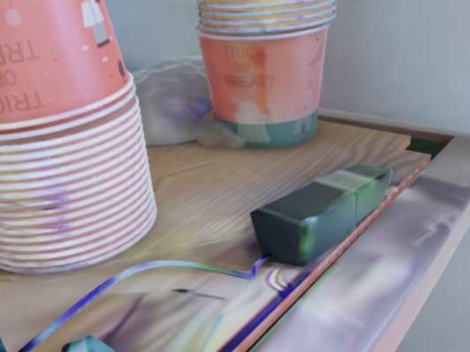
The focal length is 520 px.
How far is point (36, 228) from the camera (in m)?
0.416
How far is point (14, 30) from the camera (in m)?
0.357
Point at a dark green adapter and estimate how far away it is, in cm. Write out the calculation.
Position in the image: (336, 209)
Edges: (311, 181), (340, 240)
Span in pixels = √((340 − 311)² + (240 − 181)²) = 66 px
Actual span ≈ 5.7 cm
Distance from the camera = focal length × actual span ÷ span in pixels = 520 × 5.7 ÷ 66 = 44.9 cm
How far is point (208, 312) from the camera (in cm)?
37.9
